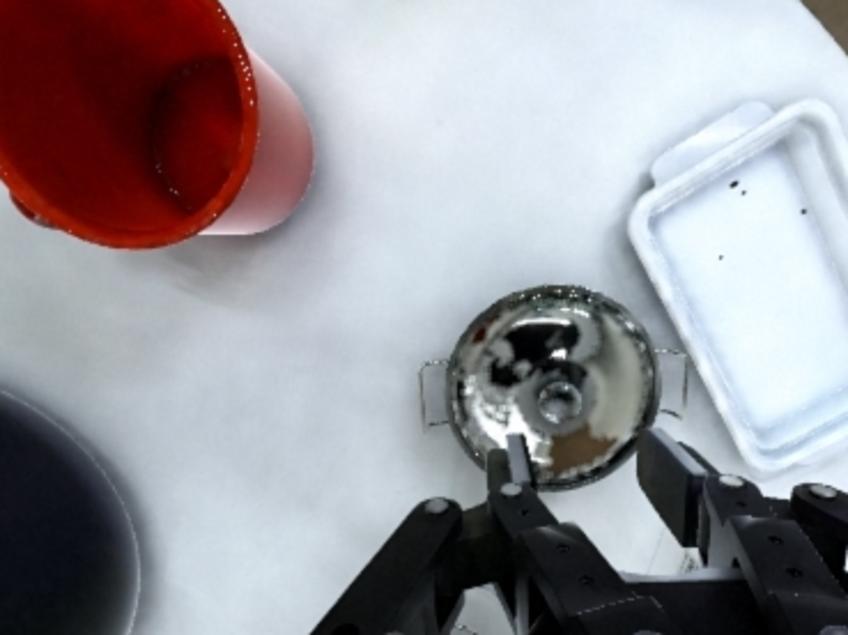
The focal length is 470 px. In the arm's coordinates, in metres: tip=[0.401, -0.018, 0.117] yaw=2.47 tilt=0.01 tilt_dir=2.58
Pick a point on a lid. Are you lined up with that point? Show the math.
Lid: at (571, 353)
Going straight down, the gripper lands at: (559, 415)
Error right in the picture ≈ 0.007 m
Error up in the picture ≈ 0.025 m
Picture right, in the arm's axes = (cos(yaw), sin(yaw)) = (cos(2.47), sin(2.47)) = (-0.783, 0.622)
Picture up, in the arm's axes = (-sin(yaw), cos(yaw)) = (-0.622, -0.783)
Move = error right × picture right + error up × picture up = 0.007 × (-0.783, 0.622) + 0.025 × (-0.622, -0.783) = (-0.021, -0.015) m
New position = tip + move = (0.401, -0.018) + (-0.021, -0.015) = (0.380, -0.033) m
Distance to move = √((-0.021)² + (-0.015)²) = 0.026 m
Lined up (within 0.02 m)? 0.026 ≥ 0.02, so no
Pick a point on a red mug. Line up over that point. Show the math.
Red mug: at (120, 21)
Going straight down, the gripper lands at: (559, 415)
Error right in the picture ≈ -0.160 m
Error up in the picture ≈ 0.158 m
Picture right, in the arm's axes = (cos(yaw), sin(yaw)) = (cos(2.47), sin(2.47)) = (-0.783, 0.622)
Picture up, in the arm's axes = (-sin(yaw), cos(yaw)) = (-0.622, -0.783)
Move = error right × picture right + error up × picture up = -0.160 × (-0.783, 0.622) + 0.158 × (-0.622, -0.783) = (0.027, -0.223) m
New position = tip + move = (0.401, -0.018) + (0.027, -0.223) = (0.428, -0.241) m
Distance to move = √(0.027² + (-0.223)²) = 0.225 m
Lined up to begin with (within 0.02 m)? 0.225 ≥ 0.02, so no
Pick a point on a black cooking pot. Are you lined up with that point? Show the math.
Black cooking pot: at (54, 601)
Going straight down, the gripper lands at: (559, 415)
Error right in the picture ≈ -0.224 m
Error up in the picture ≈ -0.071 m
Picture right, in the arm's axes = (cos(yaw), sin(yaw)) = (cos(2.47), sin(2.47)) = (-0.783, 0.622)
Picture up, in the arm's axes = (-sin(yaw), cos(yaw)) = (-0.622, -0.783)
Move = error right × picture right + error up × picture up = -0.224 × (-0.783, 0.622) + (-0.071) × (-0.622, -0.783) = (0.220, -0.084) m
New position = tip + move = (0.401, -0.018) + (0.220, -0.084) = (0.621, -0.102) m
Distance to move = √(0.220² + (-0.084)²) = 0.235 m
Lined up (within 0.02 m)? 0.235 ≥ 0.02, so no
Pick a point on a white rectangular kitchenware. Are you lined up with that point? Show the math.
White rectangular kitchenware: at (764, 208)
Going straight down, the gripper lands at: (559, 415)
Error right in the picture ≈ 0.111 m
Error up in the picture ≈ 0.083 m
Picture right, in the arm's axes = (cos(yaw), sin(yaw)) = (cos(2.47), sin(2.47)) = (-0.783, 0.622)
Picture up, in the arm's axes = (-sin(yaw), cos(yaw)) = (-0.622, -0.783)
Move = error right × picture right + error up × picture up = 0.111 × (-0.783, 0.622) + 0.083 × (-0.622, -0.783) = (-0.139, 0.004) m
New position = tip + move = (0.401, -0.018) + (-0.139, 0.004) = (0.262, -0.014) m
Distance to move = √((-0.139)² + 0.004²) = 0.139 m
Lined up (within 0.02 m)? 0.139 ≥ 0.02, so no
